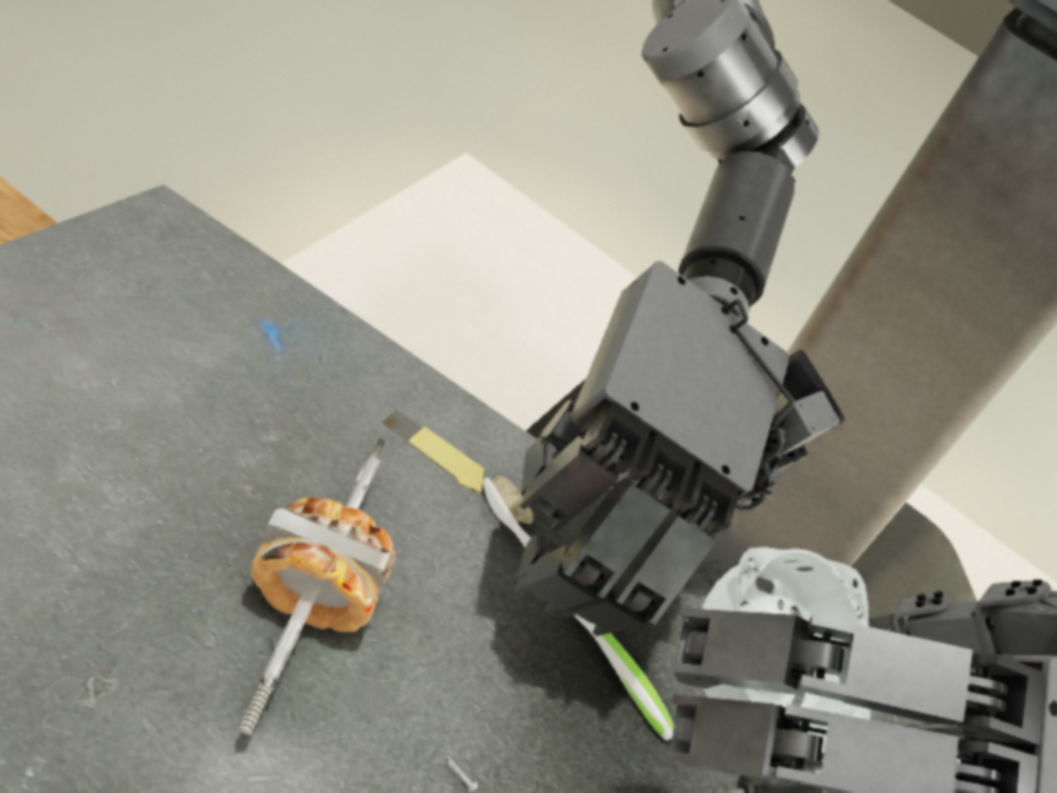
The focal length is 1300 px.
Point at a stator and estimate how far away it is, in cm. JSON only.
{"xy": [362, 569], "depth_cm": 68.0}
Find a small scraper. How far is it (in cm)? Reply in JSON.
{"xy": [461, 466], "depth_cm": 82.2}
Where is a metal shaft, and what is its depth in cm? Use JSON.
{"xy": [313, 592], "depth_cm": 69.3}
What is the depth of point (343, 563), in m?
0.67
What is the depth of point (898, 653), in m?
0.44
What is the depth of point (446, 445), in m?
0.83
